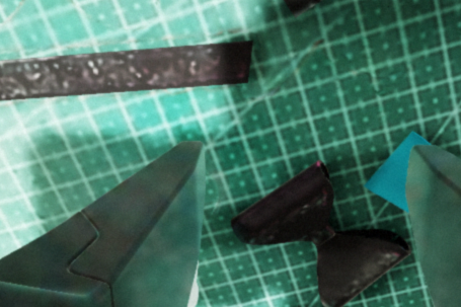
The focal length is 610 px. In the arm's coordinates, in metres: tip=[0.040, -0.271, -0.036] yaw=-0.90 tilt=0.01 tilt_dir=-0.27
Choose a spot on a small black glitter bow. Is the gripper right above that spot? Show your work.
Small black glitter bow: pixel (300, 209)
Where the gripper would land: (290, 60)
Gap right in the picture ≈ 0.003 m
Gap up in the picture ≈ -0.042 m
Picture right, in the arm's axes = (cos(yaw), sin(yaw)) = (cos(-0.90), sin(-0.90)) = (0.622, -0.783)
Picture up, in the arm's axes = (-sin(yaw), cos(yaw)) = (0.783, 0.622)
Move = gap right · picture right + gap up · picture up = 0.003 · (0.622, -0.783) + (-0.042) · (0.783, 0.622) = (-0.031, -0.028) m
New position = tip + move = (0.040, -0.271) + (-0.031, -0.028) = (0.009, -0.299) m
Length of the move = √((-0.031)² + (-0.028)²) = 0.042 m
Lined up (within 0.02 m)? 0.042 ≥ 0.02, so no
